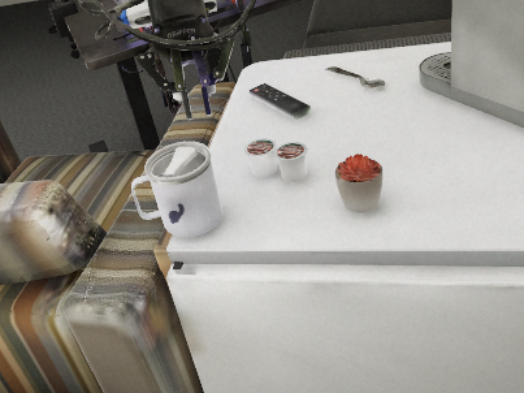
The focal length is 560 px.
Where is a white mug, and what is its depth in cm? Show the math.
Location: (177, 202)
Opposite edges: (138, 212), (219, 195)
Apparent size = sqrt((219 - 138)**2 + (212 - 195)**2) = 83 px
True size ~ 11.9 cm
Depth = focal length * true size / apparent size = 560 * 11.9 / 83 = 80.3 cm
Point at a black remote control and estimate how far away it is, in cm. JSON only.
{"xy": [288, 106], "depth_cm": 101.0}
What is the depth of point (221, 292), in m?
0.76
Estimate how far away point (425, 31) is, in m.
1.74
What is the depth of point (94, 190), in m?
1.40
